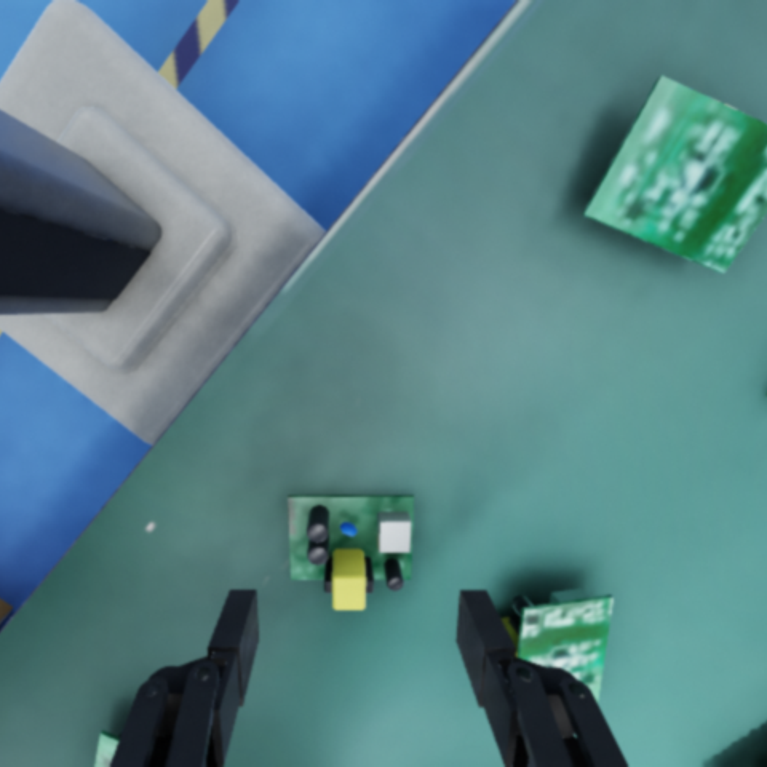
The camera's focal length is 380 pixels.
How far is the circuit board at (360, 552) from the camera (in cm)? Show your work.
Real size ≈ 4.8 cm
Edges: (289, 552), (412, 552)
Size in the image = 412 − 289 = 123 px
Distance from the camera = focal length × real size ÷ size in the image = 380 × 4.8 ÷ 123 = 14.8 cm
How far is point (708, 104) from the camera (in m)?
0.102
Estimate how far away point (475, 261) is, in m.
0.129
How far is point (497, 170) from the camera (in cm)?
12.3
